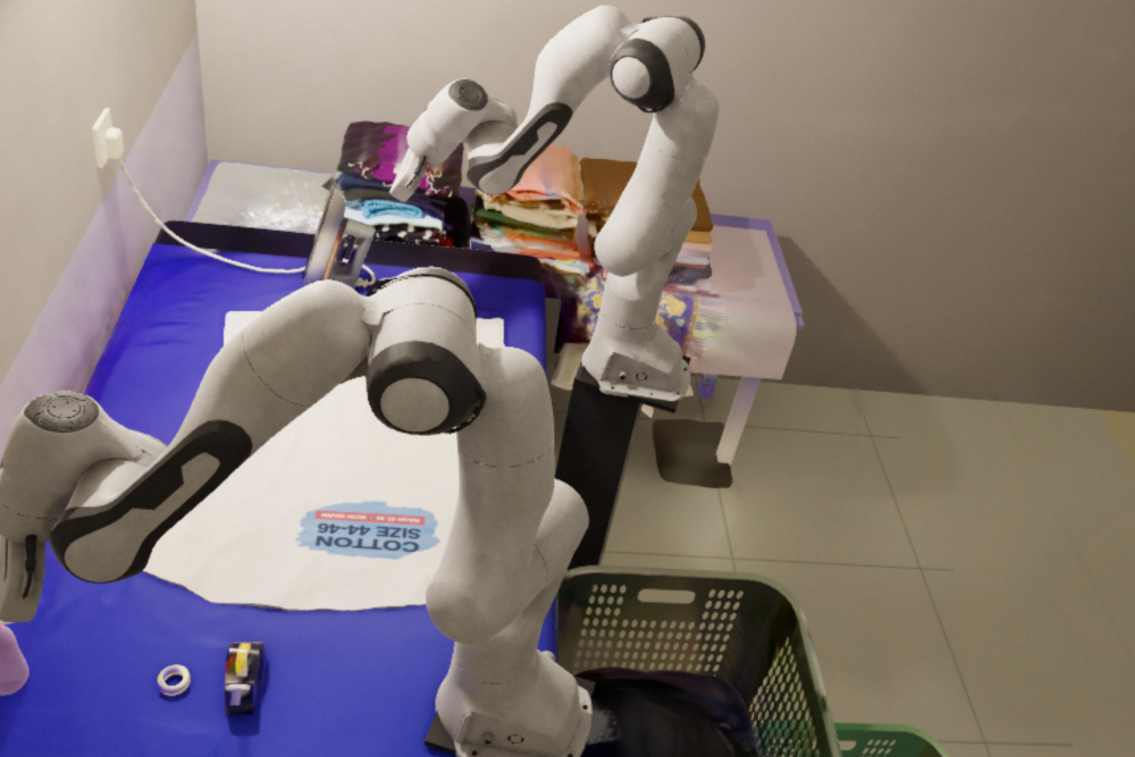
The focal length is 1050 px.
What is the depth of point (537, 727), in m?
1.42
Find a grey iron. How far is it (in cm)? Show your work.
Position in the image: (334, 269)
Endpoints: (314, 235), (367, 250)
Size in pixels = √((367 - 314)² + (250 - 235)²) = 55 px
True size ≈ 11.3 cm
Depth = focal length × true size / size in pixels = 1050 × 11.3 / 55 = 215.7 cm
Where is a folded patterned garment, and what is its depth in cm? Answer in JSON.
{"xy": [355, 166], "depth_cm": 237.3}
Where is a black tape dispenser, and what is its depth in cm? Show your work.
Position in the image: (248, 680)
Endpoints: (242, 714), (247, 642)
Size in pixels = √((247 - 242)² + (714 - 642)²) = 72 px
True size ≈ 9.6 cm
Depth = focal length × true size / size in pixels = 1050 × 9.6 / 72 = 140.0 cm
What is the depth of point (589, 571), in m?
1.79
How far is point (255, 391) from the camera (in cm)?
106.8
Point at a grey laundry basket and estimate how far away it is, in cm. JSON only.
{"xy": [746, 659], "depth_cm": 192.5}
